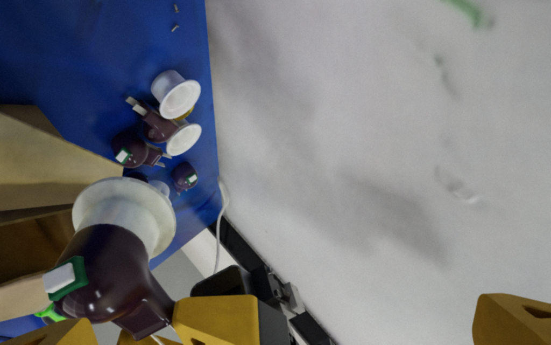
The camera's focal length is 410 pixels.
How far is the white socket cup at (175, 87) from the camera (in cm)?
42.8
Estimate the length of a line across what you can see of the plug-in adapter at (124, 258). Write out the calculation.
Real size ≈ 6.3 cm
Endpoints: (103, 322), (150, 184)
Apparent size = √((150 - 103)² + (322 - 184)²) = 146 px
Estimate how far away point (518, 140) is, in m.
0.212
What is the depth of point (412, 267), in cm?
38.1
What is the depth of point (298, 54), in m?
0.316
